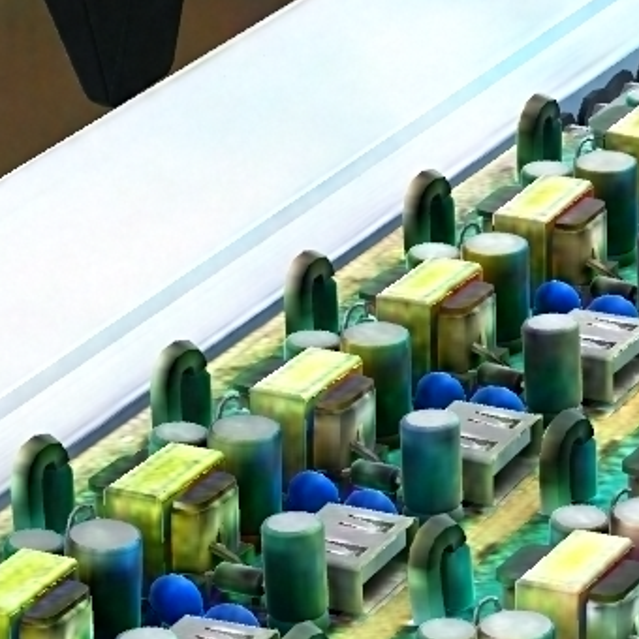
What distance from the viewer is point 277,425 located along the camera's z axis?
536mm

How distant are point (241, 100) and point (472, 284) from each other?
0.091m

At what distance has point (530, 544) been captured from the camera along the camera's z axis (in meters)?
0.514

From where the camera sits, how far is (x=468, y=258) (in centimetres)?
58.5

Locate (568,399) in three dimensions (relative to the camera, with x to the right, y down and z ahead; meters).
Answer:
(0.027, 0.009, 0.567)

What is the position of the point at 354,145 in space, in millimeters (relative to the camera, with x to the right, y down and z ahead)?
(4, -22, 646)

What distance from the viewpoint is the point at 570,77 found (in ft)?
2.217

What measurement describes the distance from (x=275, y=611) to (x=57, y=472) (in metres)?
0.036

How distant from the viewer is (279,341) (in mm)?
593

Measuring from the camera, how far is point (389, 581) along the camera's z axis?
1.731ft

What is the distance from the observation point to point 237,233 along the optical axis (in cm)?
61.8

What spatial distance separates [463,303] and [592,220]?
32 millimetres

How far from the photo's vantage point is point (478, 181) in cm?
64.2

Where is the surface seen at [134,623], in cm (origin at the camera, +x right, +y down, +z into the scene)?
(-1.8, 3.0, 51.2)

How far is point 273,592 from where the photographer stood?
0.517 meters
